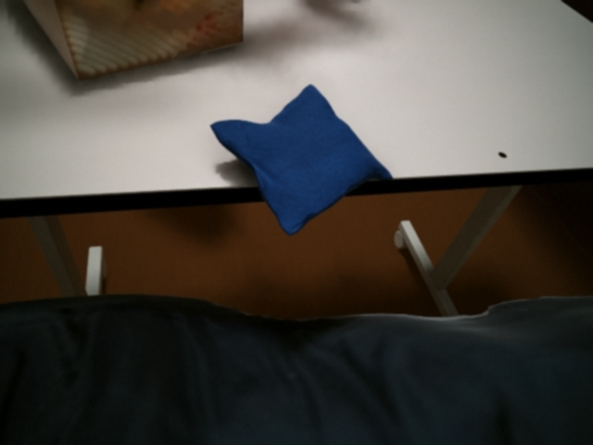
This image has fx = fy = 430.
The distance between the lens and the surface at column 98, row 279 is 31.2 inches.
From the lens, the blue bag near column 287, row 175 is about 10.5 inches away.
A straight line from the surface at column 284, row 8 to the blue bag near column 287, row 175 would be 11.6 inches long.
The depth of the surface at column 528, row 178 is 13.8 inches.
